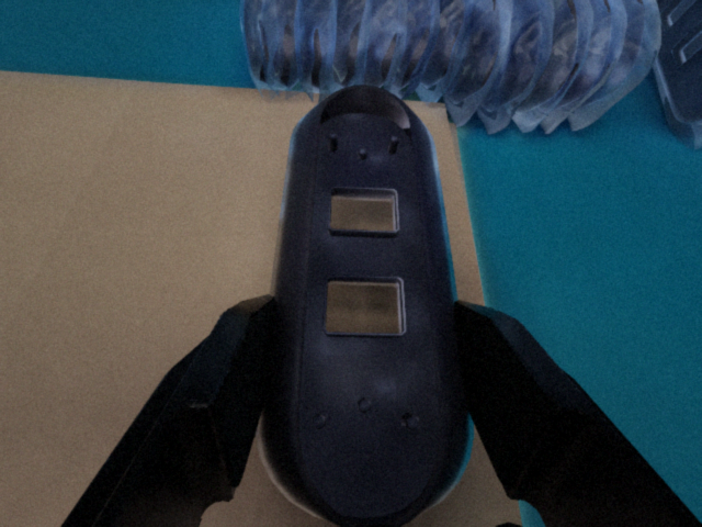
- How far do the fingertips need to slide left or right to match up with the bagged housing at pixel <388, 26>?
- Something like 1.9 centimeters to the right.
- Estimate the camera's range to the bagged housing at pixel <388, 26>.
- It's roughly 15.8 centimeters from the lens.
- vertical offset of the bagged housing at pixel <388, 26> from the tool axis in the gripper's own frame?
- It's 10.0 centimeters up in the gripper's frame.
